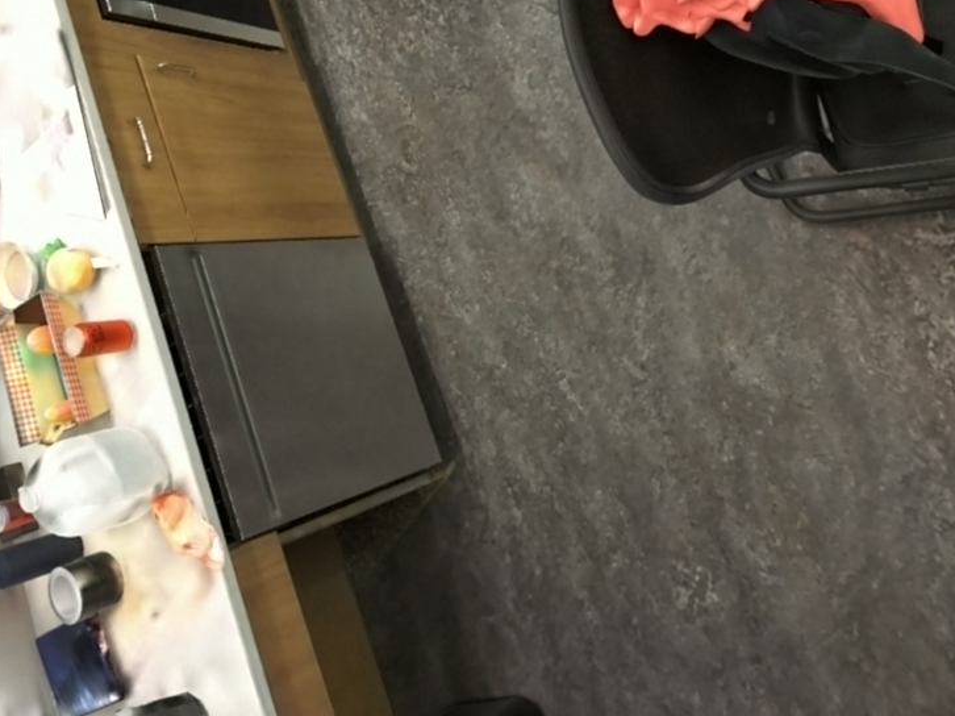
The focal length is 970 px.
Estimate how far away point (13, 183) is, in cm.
210.0
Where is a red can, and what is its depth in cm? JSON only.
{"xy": [117, 336], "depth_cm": 184.6}
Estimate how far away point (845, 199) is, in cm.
198.5
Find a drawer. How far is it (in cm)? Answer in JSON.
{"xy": [151, 167], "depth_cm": 205.6}
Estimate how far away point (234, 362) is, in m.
1.991
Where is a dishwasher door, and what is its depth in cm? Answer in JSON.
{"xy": [357, 424], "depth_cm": 221.2}
